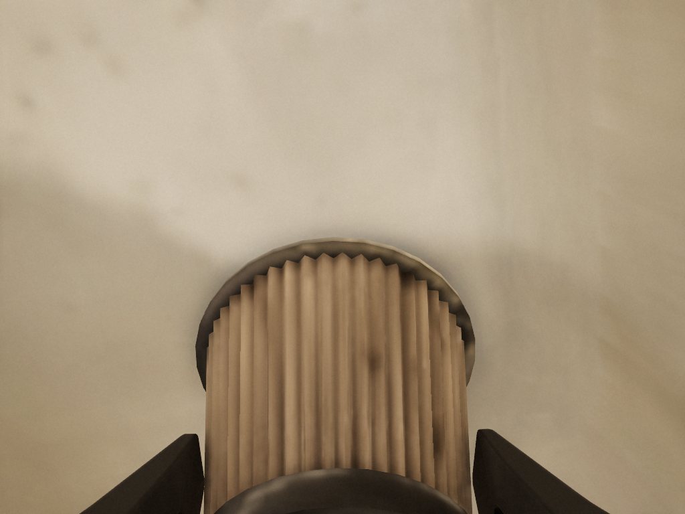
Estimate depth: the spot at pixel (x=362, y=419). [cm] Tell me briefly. Around 9 centimetres.
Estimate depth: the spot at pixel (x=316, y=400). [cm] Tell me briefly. Around 9 centimetres.
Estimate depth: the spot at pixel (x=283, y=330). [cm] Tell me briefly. Around 11 centimetres.
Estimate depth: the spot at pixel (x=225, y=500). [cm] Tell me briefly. Around 9 centimetres.
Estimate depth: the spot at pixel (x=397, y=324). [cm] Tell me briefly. Around 11 centimetres.
